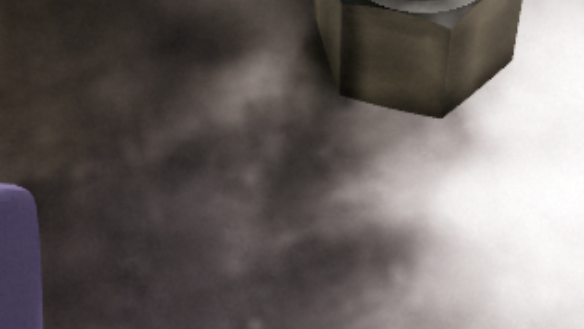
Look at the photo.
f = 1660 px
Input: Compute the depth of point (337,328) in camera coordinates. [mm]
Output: The depth is 146 mm.
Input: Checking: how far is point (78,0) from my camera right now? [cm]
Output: Looks like 16.7 cm.
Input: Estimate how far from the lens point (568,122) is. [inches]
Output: 6.2 in or so.
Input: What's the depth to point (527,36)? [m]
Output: Roughly 0.163 m from the viewpoint.
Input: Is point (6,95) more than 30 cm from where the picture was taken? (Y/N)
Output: N
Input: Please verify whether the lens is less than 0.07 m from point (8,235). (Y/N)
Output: N
